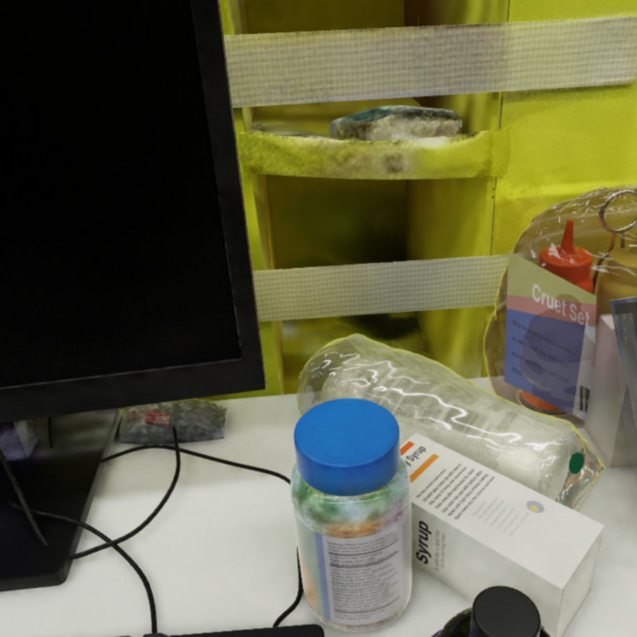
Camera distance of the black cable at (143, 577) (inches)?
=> 17.0
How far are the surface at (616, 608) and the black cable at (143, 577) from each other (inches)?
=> 12.2
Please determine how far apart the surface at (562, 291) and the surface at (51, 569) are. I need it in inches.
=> 16.7
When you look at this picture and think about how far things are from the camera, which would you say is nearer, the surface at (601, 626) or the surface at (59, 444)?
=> surface at (601, 626)
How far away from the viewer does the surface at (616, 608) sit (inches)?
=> 15.4
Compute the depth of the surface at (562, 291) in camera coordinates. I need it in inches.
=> 19.0
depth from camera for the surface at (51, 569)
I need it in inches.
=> 17.1
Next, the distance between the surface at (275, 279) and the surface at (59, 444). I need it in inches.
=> 9.5
